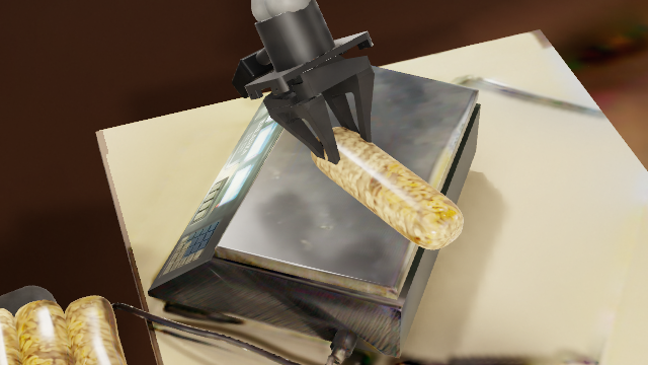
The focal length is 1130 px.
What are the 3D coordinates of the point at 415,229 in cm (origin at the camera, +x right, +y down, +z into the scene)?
(7.5, 3.8, 92.6)

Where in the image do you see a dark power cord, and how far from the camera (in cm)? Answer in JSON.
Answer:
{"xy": [141, 313], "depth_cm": 108.9}

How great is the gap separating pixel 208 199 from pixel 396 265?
0.847 feet

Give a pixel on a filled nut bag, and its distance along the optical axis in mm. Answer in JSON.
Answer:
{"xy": [351, 172], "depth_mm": 970}

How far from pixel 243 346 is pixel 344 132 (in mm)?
219

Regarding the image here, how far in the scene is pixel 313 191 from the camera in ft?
3.58

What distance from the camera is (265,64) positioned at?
1.03m

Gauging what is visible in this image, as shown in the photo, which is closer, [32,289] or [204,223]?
[204,223]

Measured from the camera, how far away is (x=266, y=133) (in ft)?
3.98

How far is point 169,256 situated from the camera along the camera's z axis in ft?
3.75

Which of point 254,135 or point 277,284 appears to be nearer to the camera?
point 277,284

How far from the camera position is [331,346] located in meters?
1.05

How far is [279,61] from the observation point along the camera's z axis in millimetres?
960

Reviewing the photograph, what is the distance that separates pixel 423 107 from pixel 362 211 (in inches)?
6.58

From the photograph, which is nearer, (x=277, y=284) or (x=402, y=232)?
(x=402, y=232)

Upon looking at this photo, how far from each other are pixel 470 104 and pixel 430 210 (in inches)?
11.03

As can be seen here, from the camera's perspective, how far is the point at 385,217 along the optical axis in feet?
3.12

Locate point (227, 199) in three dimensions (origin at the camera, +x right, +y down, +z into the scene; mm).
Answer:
(-98, 17, 1144)

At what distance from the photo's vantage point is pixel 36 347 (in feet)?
3.37
